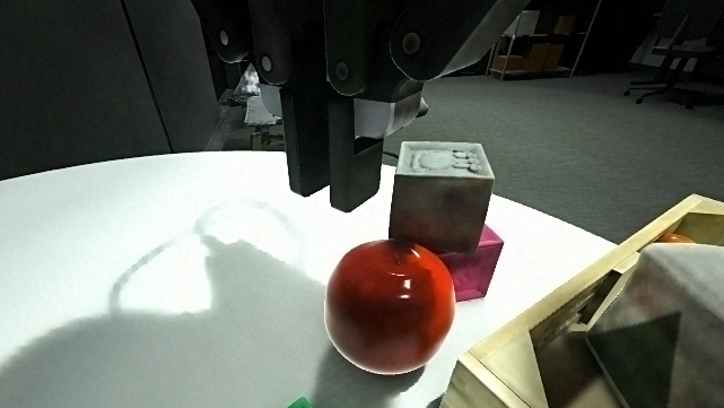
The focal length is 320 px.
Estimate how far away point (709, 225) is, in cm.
24.5
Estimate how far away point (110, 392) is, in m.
0.195
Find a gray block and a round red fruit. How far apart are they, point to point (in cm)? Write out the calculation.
Gray block: pixel (438, 188), depth ≈ 18.9 cm
Round red fruit: pixel (407, 312), depth ≈ 15.6 cm
Offset across the image ≈ 7.1 cm
Depth offset = 18.9 - 15.6 = 3.3 cm
Distance = sqrt(offset across the image^2 + depth offset^2) = sqrt(7.1^2 + 3.3^2) = 7.8 cm
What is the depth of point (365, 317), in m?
0.160
